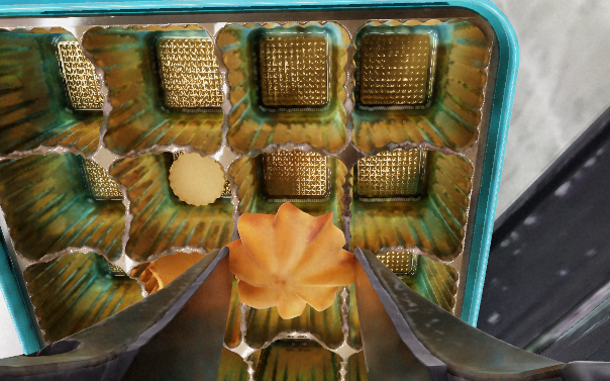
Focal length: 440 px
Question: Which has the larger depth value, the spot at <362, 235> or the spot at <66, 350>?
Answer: The spot at <362, 235>

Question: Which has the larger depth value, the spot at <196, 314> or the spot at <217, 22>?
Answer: The spot at <217, 22>

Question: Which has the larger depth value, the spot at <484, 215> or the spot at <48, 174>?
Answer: The spot at <48, 174>

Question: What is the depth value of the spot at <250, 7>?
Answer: Around 17.9 centimeters

